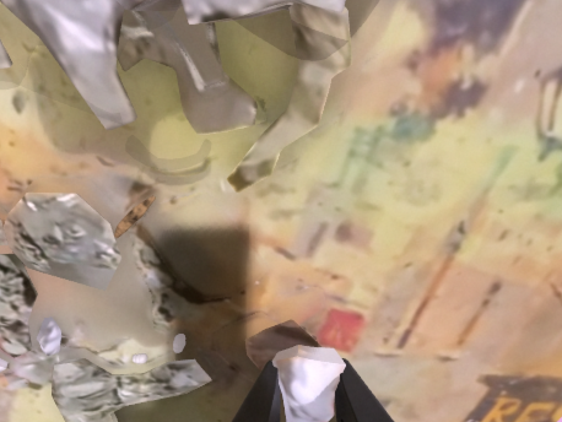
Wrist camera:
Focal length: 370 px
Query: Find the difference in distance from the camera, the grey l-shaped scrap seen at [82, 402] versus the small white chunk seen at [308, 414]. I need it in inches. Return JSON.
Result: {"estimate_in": 1.9}
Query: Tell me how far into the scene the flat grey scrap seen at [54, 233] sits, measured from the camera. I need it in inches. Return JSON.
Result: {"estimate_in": 4.7}
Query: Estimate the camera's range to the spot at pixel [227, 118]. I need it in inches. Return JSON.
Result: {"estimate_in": 4.1}
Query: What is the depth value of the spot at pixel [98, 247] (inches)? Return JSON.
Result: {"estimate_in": 4.8}
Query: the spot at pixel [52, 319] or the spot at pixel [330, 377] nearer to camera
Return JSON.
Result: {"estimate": "spot at pixel [330, 377]"}
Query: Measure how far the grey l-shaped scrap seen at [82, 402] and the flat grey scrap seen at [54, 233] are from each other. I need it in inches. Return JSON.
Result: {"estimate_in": 2.8}
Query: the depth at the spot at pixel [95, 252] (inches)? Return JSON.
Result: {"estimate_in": 4.9}
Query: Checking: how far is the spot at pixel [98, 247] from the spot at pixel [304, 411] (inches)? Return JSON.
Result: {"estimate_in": 3.2}
